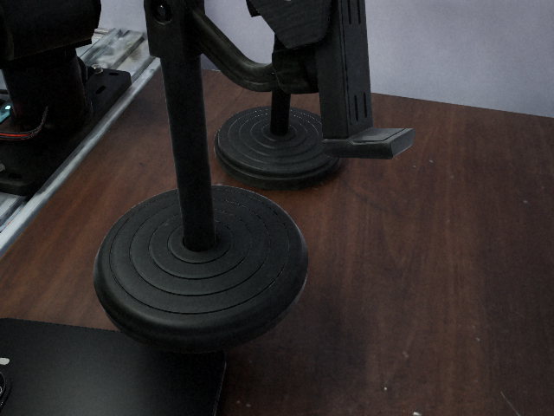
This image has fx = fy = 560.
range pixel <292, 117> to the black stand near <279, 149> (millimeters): 54
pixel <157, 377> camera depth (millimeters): 317
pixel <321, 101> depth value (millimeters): 191
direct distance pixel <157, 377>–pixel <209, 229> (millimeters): 96
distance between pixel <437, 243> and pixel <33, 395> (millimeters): 288
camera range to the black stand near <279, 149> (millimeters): 473
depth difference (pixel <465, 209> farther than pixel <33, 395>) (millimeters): 151
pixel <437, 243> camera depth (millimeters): 423
